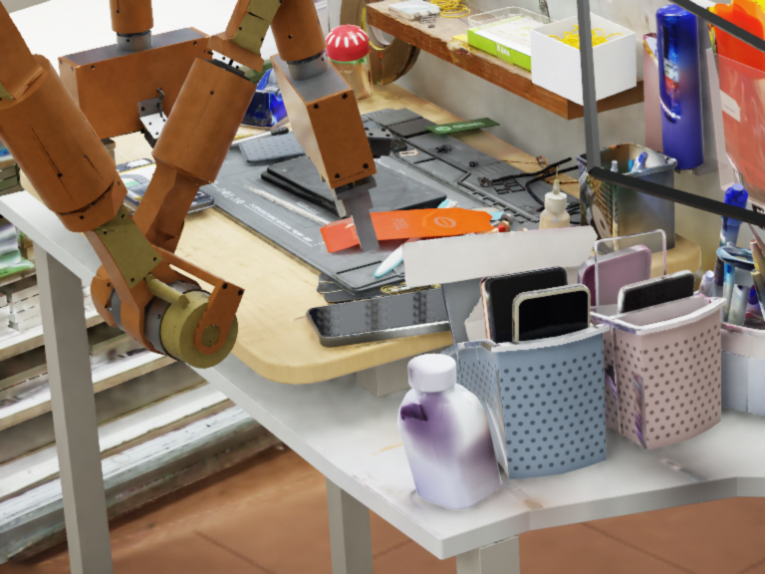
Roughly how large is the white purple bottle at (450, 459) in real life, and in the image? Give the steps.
True size: about 10.3 cm
Opposite edges: (435, 391), (462, 510)
Size in the image = sqrt((462 - 435)^2 + (510 - 391)^2) = 122 px
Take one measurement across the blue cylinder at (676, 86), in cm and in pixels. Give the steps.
True size: about 4.0 cm
Opposite edges: (659, 87), (701, 85)
Size in the image = sqrt((701 - 659)^2 + (87 - 85)^2) = 42 px
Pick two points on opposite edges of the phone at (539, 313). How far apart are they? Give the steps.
True size: about 7.1 cm
Opposite edges: (512, 318), (590, 306)
Size in the image = sqrt((590 - 512)^2 + (318 - 306)^2) = 79 px
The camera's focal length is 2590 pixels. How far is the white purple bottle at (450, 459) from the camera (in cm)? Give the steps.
Distance = focal length * true size / size in the image = 2590 * 10.3 / 122 = 218.7 cm
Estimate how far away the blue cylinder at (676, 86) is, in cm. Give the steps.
Distance = focal length * true size / size in the image = 2590 * 4.0 / 42 = 246.7 cm
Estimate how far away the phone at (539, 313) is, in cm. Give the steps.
Distance = focal length * true size / size in the image = 2590 * 7.1 / 79 = 232.8 cm
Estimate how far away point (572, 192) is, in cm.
269.3
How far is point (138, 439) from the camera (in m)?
3.850
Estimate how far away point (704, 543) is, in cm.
362.0
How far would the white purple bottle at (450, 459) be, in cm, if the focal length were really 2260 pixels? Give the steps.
Distance = focal length * true size / size in the image = 2260 * 10.3 / 122 = 190.8 cm
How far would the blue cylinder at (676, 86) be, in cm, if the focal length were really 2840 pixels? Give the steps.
Distance = focal length * true size / size in the image = 2840 * 4.0 / 42 = 270.5 cm
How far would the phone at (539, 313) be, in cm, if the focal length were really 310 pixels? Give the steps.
Distance = focal length * true size / size in the image = 310 * 7.1 / 79 = 27.9 cm
